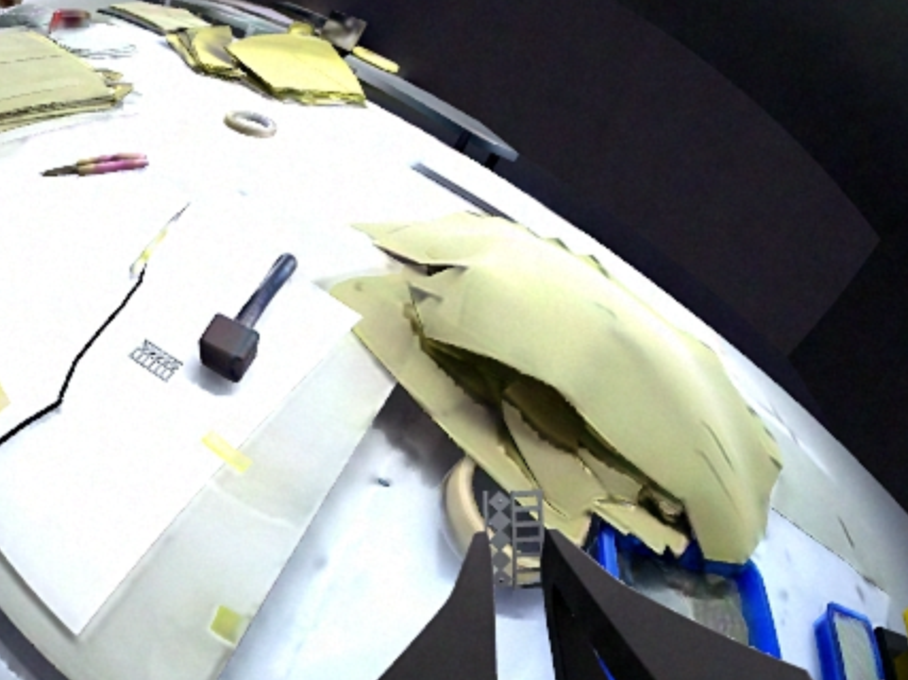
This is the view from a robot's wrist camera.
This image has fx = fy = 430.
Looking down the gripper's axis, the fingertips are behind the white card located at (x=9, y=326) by 5cm.
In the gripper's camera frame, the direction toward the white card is up.
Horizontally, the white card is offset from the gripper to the left.
